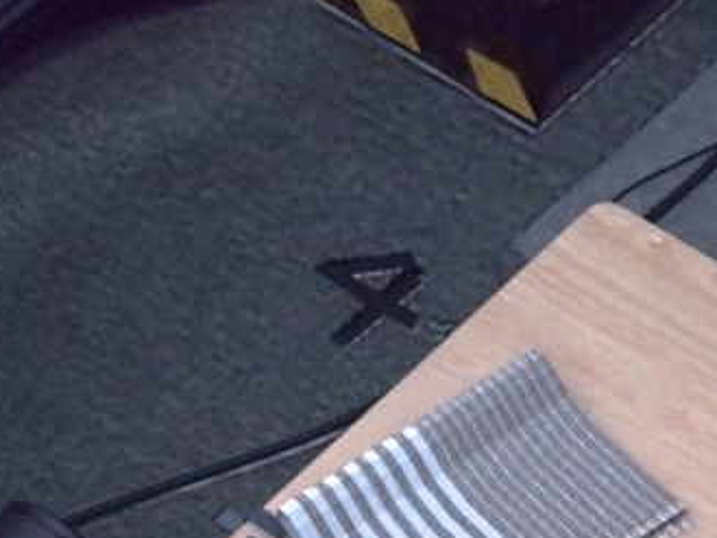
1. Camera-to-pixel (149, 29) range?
5.76 m
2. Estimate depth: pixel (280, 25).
5.76 m
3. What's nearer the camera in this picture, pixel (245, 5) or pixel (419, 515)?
Pixel (419, 515)
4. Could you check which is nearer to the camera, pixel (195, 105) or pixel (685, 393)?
Pixel (685, 393)
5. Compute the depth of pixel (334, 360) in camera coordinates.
5.40 m
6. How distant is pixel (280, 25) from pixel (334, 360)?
0.53 m
